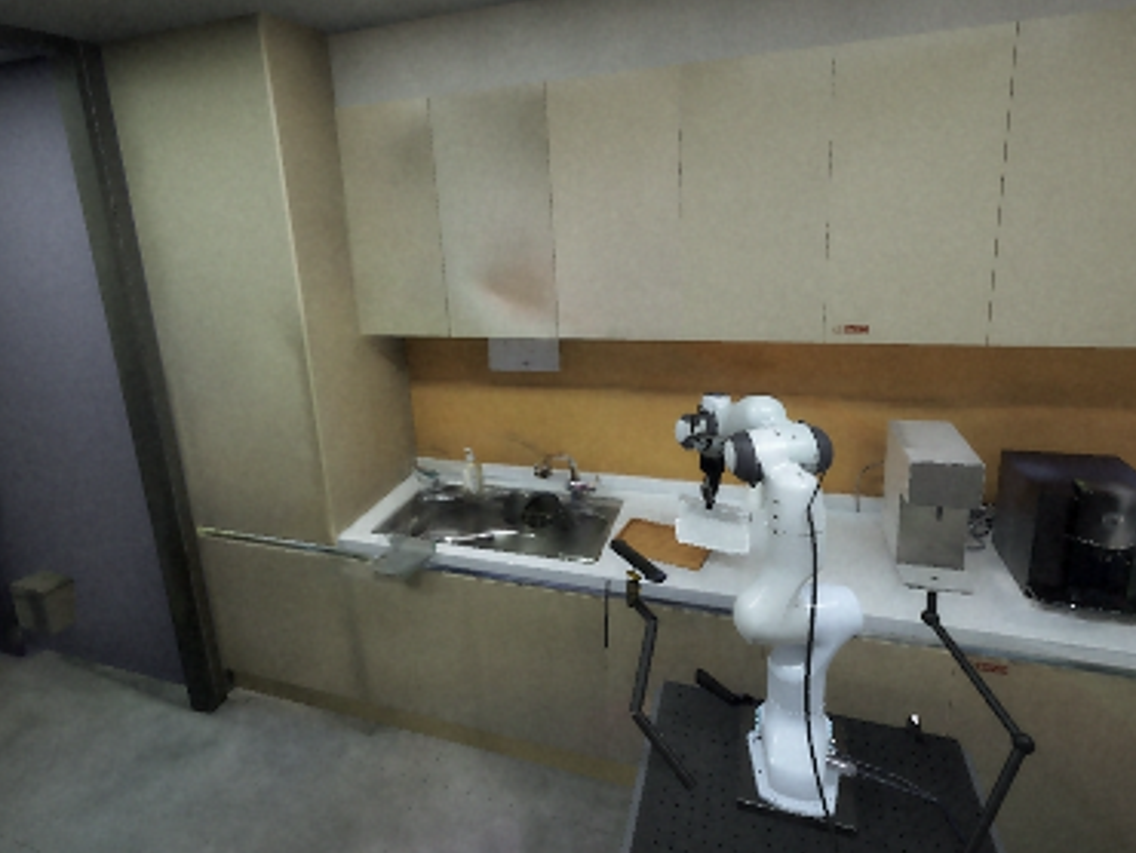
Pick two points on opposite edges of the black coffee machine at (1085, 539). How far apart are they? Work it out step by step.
Physical size ≈ 44.2 cm
Edge pixels: (1081, 610), (1090, 454)
Apparent size = √((1090 - 1081)² + (610 - 454)²) = 156 px
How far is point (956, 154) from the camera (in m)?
1.675
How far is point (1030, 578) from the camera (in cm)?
172.1
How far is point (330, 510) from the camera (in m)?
2.294
